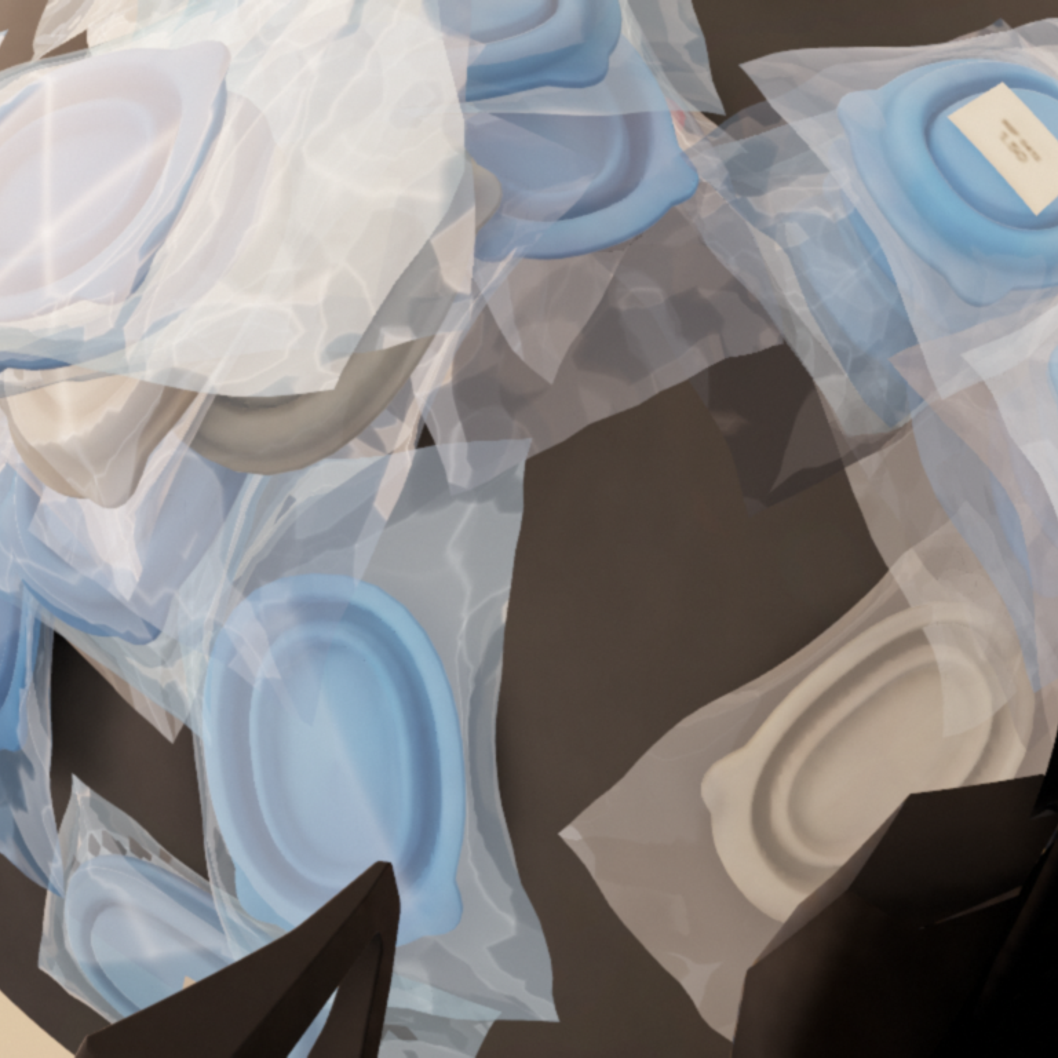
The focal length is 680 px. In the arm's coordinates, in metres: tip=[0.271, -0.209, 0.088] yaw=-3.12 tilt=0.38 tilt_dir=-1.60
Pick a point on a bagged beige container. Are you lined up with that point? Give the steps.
Bagged beige container: pixel (971, 699)
Where the gripper would land: (609, 760)
Offset right in the image ~ 0.133 m
Offset up in the image ~ 0.016 m
Image right, in the arm's axes = (cos(yaw), sin(yaw)) = (cos(-3.12), sin(-3.12)) = (-1.000, -0.022)
Image up, in the arm's axes = (-sin(yaw), cos(yaw)) = (0.022, -1.000)
Move = offset right * image right + offset up * image up = 0.133 * (-1.000, -0.022) + 0.016 * (0.022, -1.000) = (-0.133, -0.019) m
New position = tip + move = (0.271, -0.209) + (-0.133, -0.019) = (0.138, -0.228) m
Distance to move = sqrt((-0.133)**2 + (-0.019)**2) = 0.134 m
Lined up (within 0.02 m)? 0.134 >= 0.02, so no
